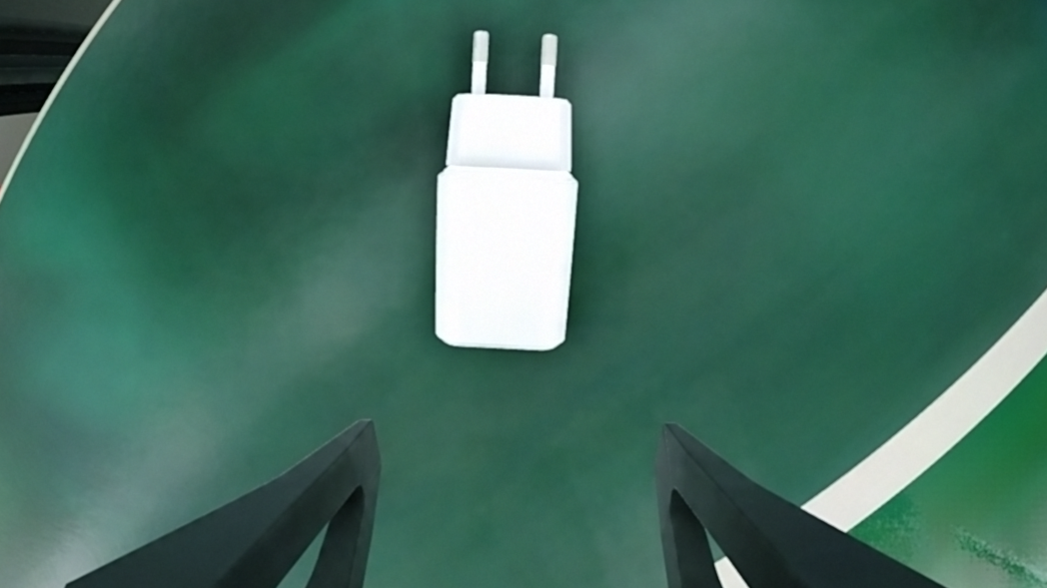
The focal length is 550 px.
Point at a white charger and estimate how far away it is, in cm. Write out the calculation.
Position in the image: (522, 154)
Edges: (498, 347), (512, 95)
Apparent size = √((512 - 498)² + (347 - 95)²) = 252 px
Physical size ≈ 7.0 cm
Depth = focal length × physical size / apparent size = 550 × 7.0 / 252 = 15.3 cm
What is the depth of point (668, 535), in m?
0.104
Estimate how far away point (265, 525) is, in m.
0.066
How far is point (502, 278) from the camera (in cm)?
14.6
